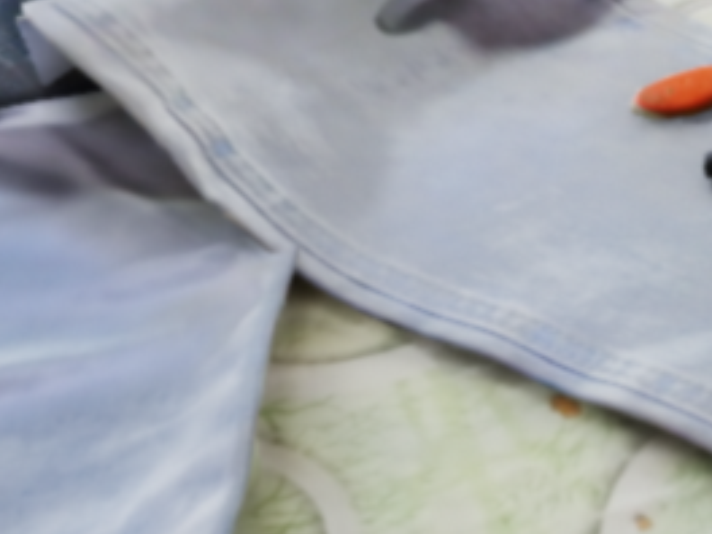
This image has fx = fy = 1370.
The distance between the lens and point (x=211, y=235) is 18.2 in.
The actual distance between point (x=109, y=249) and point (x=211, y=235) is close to 1.3 in.
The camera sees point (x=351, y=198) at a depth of 18.4 in.
